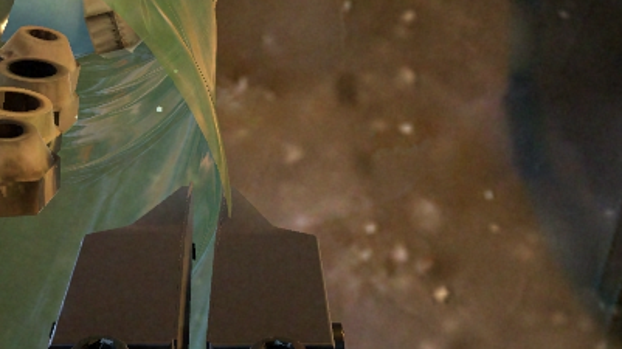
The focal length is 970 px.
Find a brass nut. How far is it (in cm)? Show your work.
Location: (8, 172)
Opposite edges: (4, 118), (4, 217)
Apparent size = 217 - 118 = 99 px
Real size: about 2.6 cm
Distance from the camera = focal length * real size / apparent size = 970 * 2.6 / 99 = 25.5 cm
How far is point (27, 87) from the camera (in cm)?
27.7
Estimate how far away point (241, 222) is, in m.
0.126
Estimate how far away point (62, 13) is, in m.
0.319
